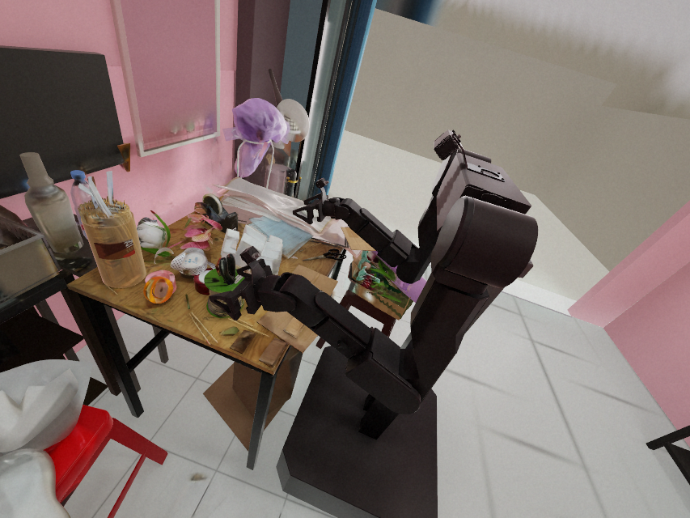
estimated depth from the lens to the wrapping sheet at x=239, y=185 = 125.1cm
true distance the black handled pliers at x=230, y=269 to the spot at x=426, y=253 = 60.6cm
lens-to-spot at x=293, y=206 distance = 127.8cm
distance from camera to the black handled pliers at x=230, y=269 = 71.2cm
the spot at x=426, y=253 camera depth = 90.6cm
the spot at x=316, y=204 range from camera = 91.7cm
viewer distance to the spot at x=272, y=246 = 92.5cm
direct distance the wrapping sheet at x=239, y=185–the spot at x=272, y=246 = 50.1cm
